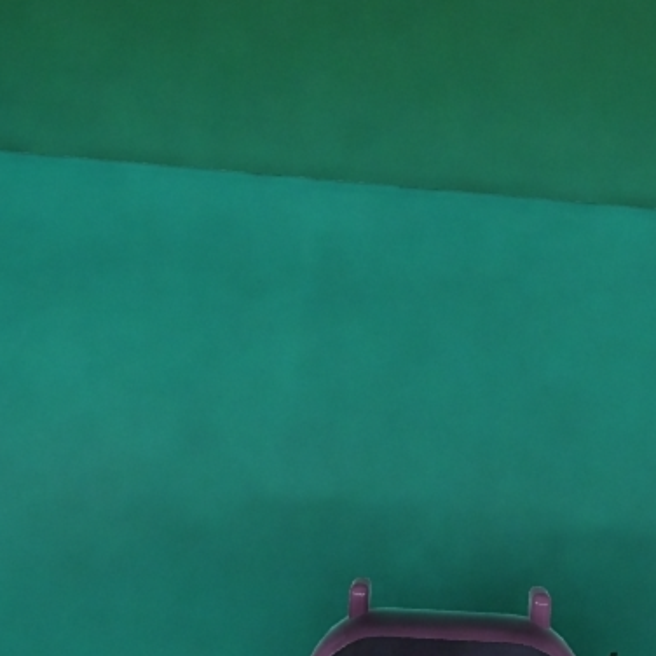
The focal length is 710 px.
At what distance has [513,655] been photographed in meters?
0.083

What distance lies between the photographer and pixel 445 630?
8.6 centimetres

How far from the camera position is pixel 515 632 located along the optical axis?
8.5 centimetres

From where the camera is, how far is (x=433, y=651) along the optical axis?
8.5 centimetres

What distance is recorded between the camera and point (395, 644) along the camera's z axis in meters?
0.086
